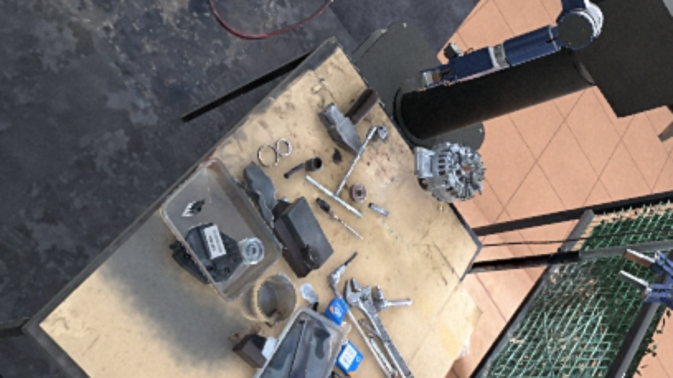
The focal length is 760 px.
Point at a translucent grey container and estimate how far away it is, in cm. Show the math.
Location: (281, 299)
Opposite edges: (239, 308), (296, 293)
Size in pixels = sqrt((296 - 239)^2 + (308 - 293)^2) = 59 px
Physical size ≈ 10.3 cm
Distance = focal length * physical size / size in pixels = 760 * 10.3 / 59 = 132.7 cm
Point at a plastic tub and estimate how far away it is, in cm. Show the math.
Location: (210, 179)
Opposite edges: (185, 180), (257, 279)
Size in pixels = sqrt((257 - 185)^2 + (279 - 180)^2) = 122 px
Physical size ≈ 22.0 cm
Distance = focal length * physical size / size in pixels = 760 * 22.0 / 122 = 137.0 cm
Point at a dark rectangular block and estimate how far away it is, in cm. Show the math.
Location: (299, 228)
Opposite edges: (279, 199), (316, 268)
Size in pixels = sqrt((316 - 279)^2 + (268 - 199)^2) = 78 px
Physical size ≈ 15.0 cm
Distance = focal length * physical size / size in pixels = 760 * 15.0 / 78 = 146.2 cm
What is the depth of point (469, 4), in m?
3.23
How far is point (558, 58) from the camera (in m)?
1.80
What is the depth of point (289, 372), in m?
1.38
